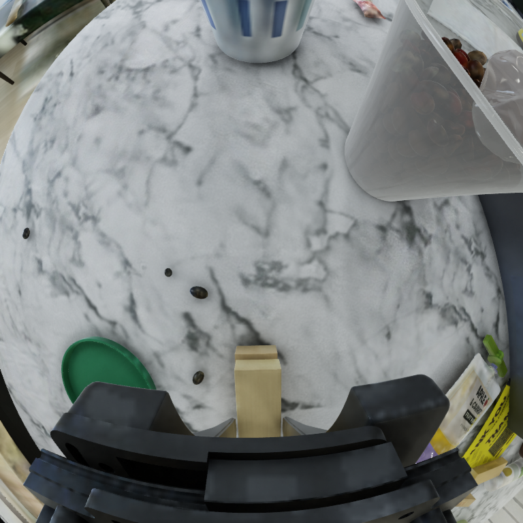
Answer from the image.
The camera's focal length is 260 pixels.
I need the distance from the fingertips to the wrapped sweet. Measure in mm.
Approximately 339 mm
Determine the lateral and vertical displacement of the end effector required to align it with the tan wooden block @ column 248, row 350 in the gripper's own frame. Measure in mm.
6 mm left, 38 mm up
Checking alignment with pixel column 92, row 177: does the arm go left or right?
Left
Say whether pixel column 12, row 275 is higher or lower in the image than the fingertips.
Higher
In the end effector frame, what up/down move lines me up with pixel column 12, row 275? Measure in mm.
76 mm up
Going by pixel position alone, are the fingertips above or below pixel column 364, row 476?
Above
